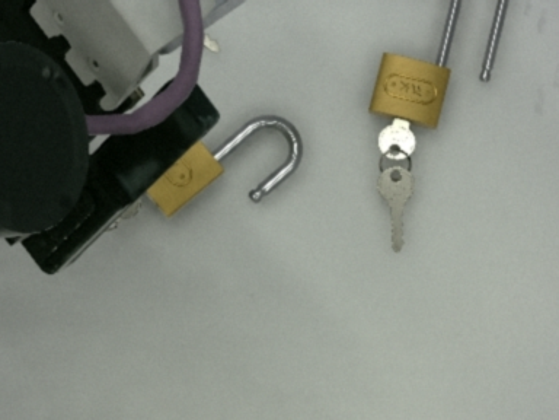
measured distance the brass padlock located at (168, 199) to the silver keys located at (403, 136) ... 103 mm
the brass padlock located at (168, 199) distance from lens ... 1073 mm
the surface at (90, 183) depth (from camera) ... 890 mm
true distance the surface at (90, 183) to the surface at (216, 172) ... 191 mm
